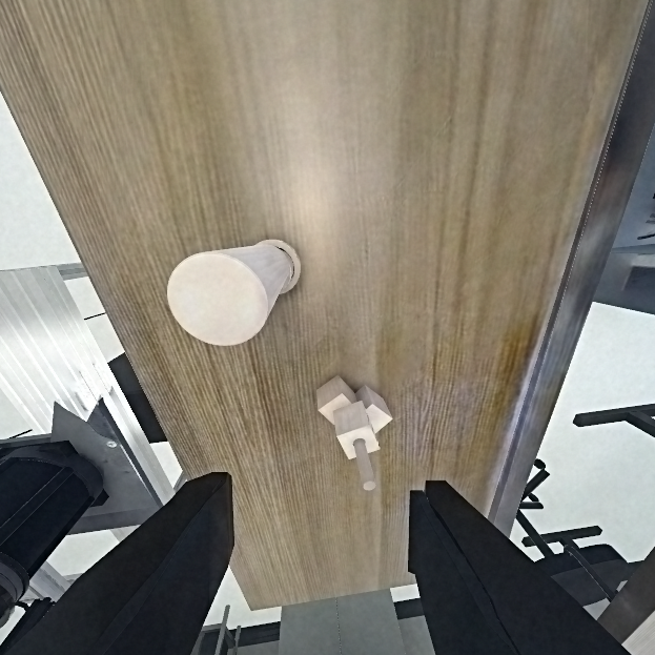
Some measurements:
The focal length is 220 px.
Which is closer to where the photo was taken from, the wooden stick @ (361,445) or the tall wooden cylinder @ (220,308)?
tall wooden cylinder
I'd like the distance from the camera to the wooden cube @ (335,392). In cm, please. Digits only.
20.3
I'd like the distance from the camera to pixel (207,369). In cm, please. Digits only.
20.8
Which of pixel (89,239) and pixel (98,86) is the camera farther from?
pixel (89,239)
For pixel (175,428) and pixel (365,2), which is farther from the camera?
pixel (175,428)
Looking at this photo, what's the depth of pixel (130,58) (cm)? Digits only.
12.6
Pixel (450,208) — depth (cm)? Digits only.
17.4
